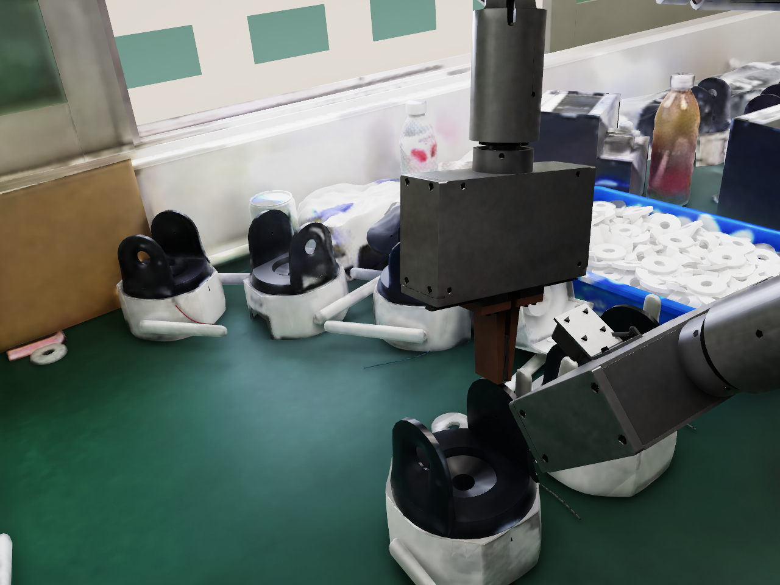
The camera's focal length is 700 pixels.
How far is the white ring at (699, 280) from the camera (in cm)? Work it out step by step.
Physical size: about 4.4 cm
Edges: (686, 285), (726, 285)
Size in pixels = 726 - 686 = 40 px
Distance = focal length * physical size / size in pixels = 700 * 4.4 / 40 = 77.0 cm
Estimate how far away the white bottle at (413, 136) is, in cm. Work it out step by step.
Physical size: about 5.6 cm
Edges: (399, 137), (436, 135)
Size in pixels = sqrt((436 - 399)^2 + (137 - 135)^2) = 37 px
Distance = focal length * physical size / size in pixels = 700 * 5.6 / 37 = 105.9 cm
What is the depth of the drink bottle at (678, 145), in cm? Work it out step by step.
Physical size: about 6.4 cm
Edges: (652, 142), (695, 148)
Size in pixels = sqrt((695 - 652)^2 + (148 - 142)^2) = 43 px
Distance = focal length * physical size / size in pixels = 700 * 6.4 / 43 = 104.2 cm
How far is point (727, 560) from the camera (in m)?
0.542
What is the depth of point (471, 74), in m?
0.470
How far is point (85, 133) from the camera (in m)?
0.913
